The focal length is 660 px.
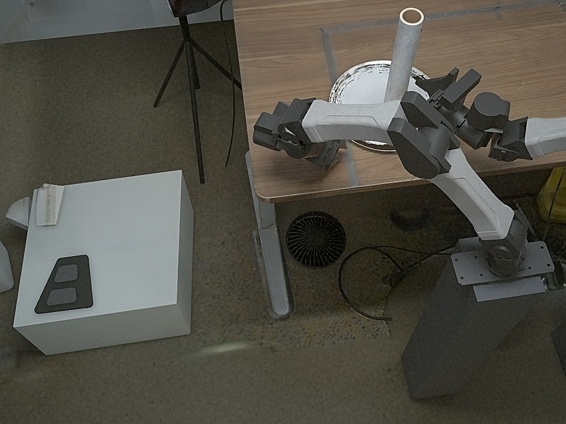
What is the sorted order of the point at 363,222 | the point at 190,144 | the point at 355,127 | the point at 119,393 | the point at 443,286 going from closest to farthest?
the point at 355,127, the point at 443,286, the point at 119,393, the point at 363,222, the point at 190,144

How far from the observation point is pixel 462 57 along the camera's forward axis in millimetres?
1614

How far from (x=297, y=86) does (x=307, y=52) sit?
0.365 ft

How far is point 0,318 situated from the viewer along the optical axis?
7.316 ft

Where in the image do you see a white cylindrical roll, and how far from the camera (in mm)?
(399, 62), 1351 mm

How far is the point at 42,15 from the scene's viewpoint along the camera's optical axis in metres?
2.721

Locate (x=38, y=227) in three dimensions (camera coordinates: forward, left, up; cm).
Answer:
(206.8, 76.3, -4.9)

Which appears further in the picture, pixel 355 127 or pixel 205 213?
pixel 205 213

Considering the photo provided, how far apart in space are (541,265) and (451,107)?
1.228ft

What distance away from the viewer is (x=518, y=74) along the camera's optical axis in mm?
1585

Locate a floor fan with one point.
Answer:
(320, 245)

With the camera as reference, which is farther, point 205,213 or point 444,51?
point 205,213

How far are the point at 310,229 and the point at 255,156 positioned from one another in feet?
2.675

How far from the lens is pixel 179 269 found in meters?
2.029

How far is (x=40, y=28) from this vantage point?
2.776 meters

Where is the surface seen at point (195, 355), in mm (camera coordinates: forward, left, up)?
(2158, 284, -468)

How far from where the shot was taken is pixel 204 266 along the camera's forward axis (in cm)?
230.8

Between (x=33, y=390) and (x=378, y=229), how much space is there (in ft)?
4.165

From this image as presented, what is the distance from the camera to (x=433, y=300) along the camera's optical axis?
5.399 feet
